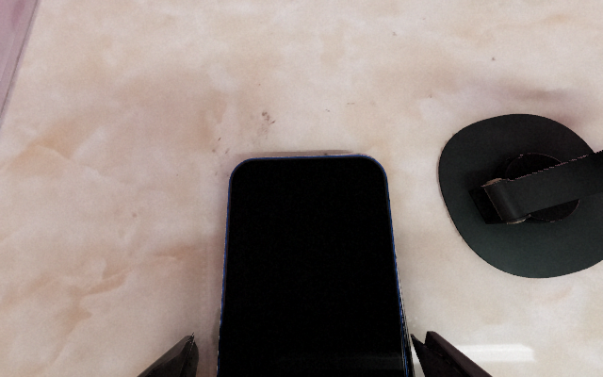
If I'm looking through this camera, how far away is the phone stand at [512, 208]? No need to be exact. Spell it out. Nine centimetres
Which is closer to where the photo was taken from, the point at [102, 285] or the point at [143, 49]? The point at [102, 285]
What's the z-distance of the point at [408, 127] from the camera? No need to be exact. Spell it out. Twelve centimetres
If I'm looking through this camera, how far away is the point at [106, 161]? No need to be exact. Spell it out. Twelve centimetres
